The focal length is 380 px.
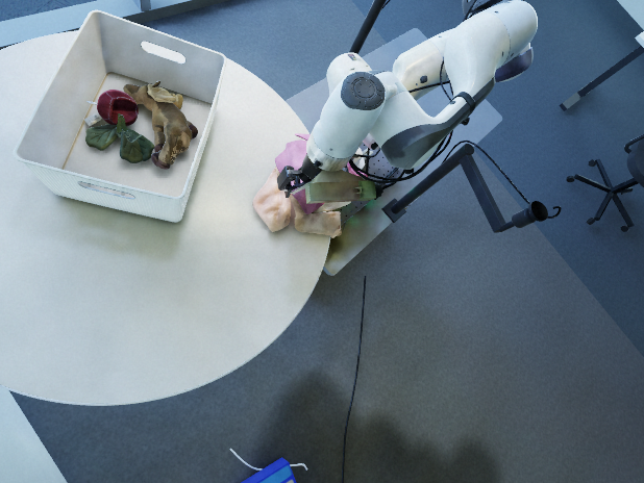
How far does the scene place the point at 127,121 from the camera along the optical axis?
2.846 ft

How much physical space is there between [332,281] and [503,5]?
62.70 inches

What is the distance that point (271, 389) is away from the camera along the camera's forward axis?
6.039ft

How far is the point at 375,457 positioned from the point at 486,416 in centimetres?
71.5

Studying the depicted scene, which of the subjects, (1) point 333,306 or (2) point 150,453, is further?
(1) point 333,306

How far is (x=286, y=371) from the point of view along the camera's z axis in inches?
74.46

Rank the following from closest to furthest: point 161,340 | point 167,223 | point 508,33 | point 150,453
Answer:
point 508,33 < point 161,340 < point 167,223 < point 150,453

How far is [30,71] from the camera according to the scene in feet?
2.85

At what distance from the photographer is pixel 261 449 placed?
1.74 metres

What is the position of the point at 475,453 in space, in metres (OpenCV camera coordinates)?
(0.827, 1.141, 2.068)

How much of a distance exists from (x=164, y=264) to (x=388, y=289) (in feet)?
5.24

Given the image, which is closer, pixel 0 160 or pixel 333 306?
pixel 0 160

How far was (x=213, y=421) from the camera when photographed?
1.72 meters

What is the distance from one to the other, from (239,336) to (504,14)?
0.82m

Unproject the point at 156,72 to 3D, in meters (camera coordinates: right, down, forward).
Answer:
(-0.399, -0.409, 0.919)

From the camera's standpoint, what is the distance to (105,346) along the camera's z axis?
0.74m

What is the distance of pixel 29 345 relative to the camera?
27.68 inches

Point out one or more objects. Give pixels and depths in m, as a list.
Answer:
- brown plush toy [173, 138]: 0.862 m
